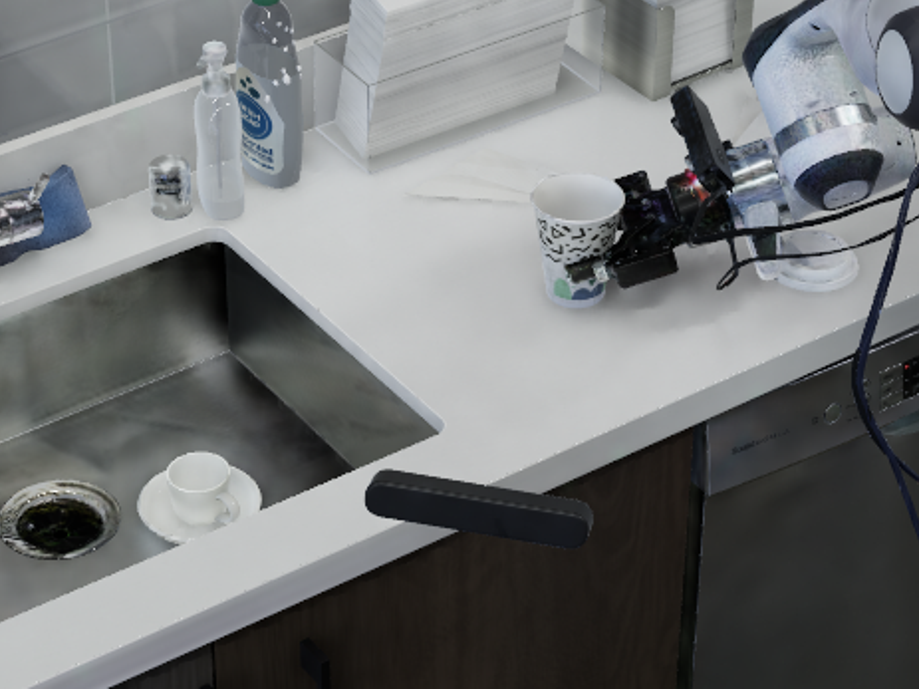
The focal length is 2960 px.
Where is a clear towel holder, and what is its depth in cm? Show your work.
Position in the image: (405, 126)
Edges: (315, 110), (603, 56)
Size in pixels = √((603 - 315)² + (110 - 56)²) = 293 px
True size ≈ 31.9 cm
Depth = focal length × true size / size in pixels = 2960 × 31.9 / 293 = 322.3 cm
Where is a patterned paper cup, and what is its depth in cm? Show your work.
Position in the image: (576, 203)
Edges: (577, 171), (577, 307)
Size in pixels = 307 - 171 = 136 px
True size ≈ 13.3 cm
Depth = focal length × true size / size in pixels = 2960 × 13.3 / 136 = 289.5 cm
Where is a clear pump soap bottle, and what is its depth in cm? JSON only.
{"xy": [221, 116], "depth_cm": 296.5}
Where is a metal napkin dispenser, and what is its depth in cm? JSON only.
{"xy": [632, 40], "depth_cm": 319.1}
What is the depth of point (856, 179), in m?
2.736
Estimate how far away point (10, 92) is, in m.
2.935
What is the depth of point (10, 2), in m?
2.881
